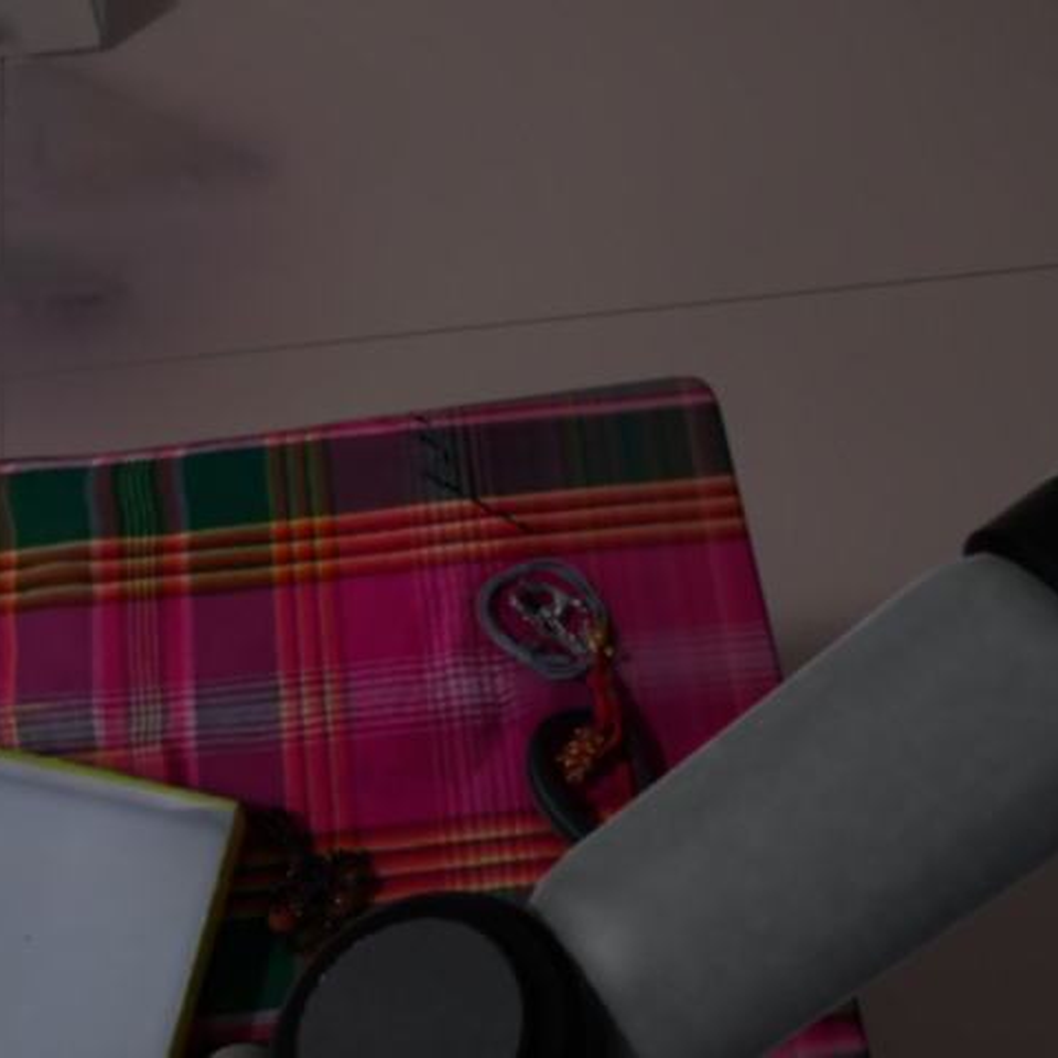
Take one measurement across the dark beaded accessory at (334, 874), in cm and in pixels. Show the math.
Physical size ~ 3.5 cm
Opposite edges: (280, 882), (365, 870)
Size in pixels = sqrt((365 - 280)**2 + (882 - 870)**2) = 86 px
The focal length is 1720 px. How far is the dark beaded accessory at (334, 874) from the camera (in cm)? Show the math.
Distance = focal length * physical size / size in pixels = 1720 * 3.5 / 86 = 70.0 cm
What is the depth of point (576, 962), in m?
0.324
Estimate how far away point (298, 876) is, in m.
0.711
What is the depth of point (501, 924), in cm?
32.9
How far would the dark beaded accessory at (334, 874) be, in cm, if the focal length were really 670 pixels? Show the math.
Distance = focal length * physical size / size in pixels = 670 * 3.5 / 86 = 27.3 cm
